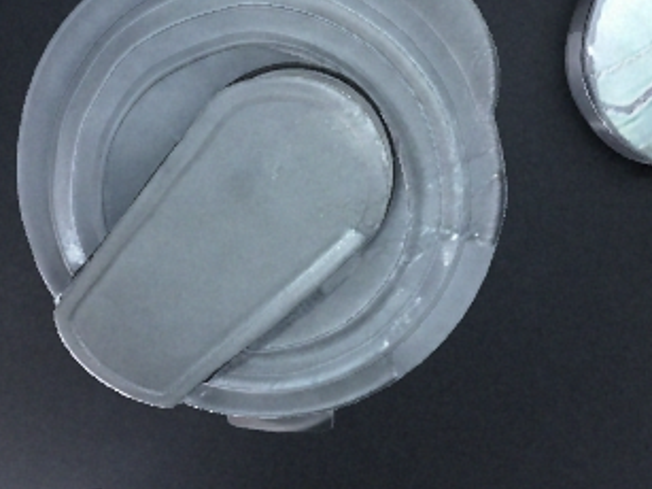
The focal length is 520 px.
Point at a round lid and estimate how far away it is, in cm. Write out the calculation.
Location: (304, 183)
Endpoints: (16, 173), (504, 173)
Size in the image = 504 - 16 = 488 px
Actual size ≈ 8.5 cm
Distance from the camera = focal length · actual size / size in the image = 520 · 8.5 / 488 = 9.1 cm
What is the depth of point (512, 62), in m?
0.304
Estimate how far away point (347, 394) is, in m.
0.104
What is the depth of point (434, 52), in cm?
8.5
